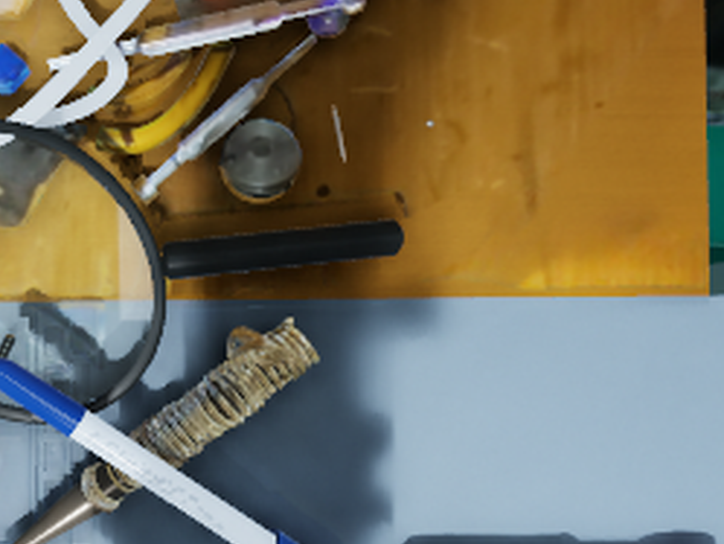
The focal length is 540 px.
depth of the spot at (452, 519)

The spot at (452, 519) lies at roughly 19.5 centimetres from the camera.

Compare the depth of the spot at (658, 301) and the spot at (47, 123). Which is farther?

Of the spot at (658, 301) and the spot at (47, 123), the one with the larger depth is the spot at (658, 301).

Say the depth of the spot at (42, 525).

Looking through the camera, the spot at (42, 525) is about 14.0 centimetres away.

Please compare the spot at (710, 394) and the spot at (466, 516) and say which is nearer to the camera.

Comparing how far the spot at (710, 394) and the spot at (466, 516) are from the camera, the nearer is the spot at (466, 516).

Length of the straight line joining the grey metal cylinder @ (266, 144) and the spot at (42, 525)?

A string stretched from the grey metal cylinder @ (266, 144) to the spot at (42, 525) would measure 14.3 centimetres.

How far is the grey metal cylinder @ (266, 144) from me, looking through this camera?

The grey metal cylinder @ (266, 144) is at a depth of 18.2 centimetres.

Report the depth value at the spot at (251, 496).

The distance between the lens and the spot at (251, 496) is 17.3 centimetres.

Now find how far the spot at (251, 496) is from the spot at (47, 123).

The Euclidean distance from the spot at (47, 123) to the spot at (251, 496) measures 14.1 centimetres.

